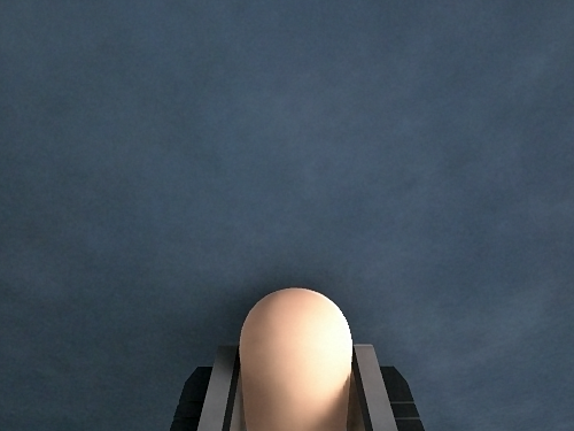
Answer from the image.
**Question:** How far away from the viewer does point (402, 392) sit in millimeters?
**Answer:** 89 millimetres.

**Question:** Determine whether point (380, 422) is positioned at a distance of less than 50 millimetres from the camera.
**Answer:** No.

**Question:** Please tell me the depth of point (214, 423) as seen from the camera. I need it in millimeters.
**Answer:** 78 millimetres.

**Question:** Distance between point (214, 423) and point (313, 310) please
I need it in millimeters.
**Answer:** 31 millimetres.

